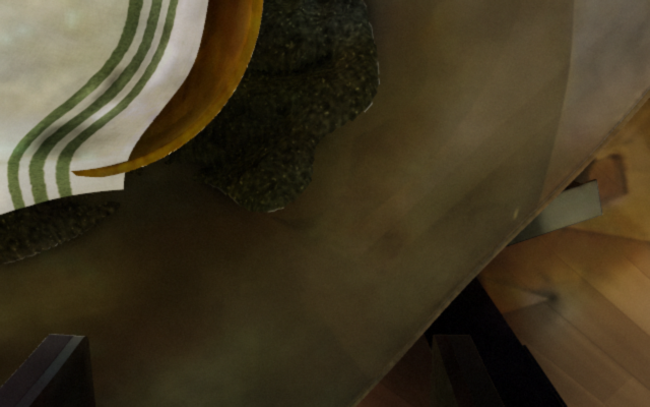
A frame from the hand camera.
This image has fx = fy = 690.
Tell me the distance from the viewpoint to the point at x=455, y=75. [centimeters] 68.9 cm
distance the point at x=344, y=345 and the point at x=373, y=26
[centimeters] 35.2 cm
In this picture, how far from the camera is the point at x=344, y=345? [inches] 30.8 in
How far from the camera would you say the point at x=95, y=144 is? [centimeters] 50.1 cm
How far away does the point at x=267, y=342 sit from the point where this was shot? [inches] 30.3 in
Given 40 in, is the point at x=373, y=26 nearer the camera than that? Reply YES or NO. YES
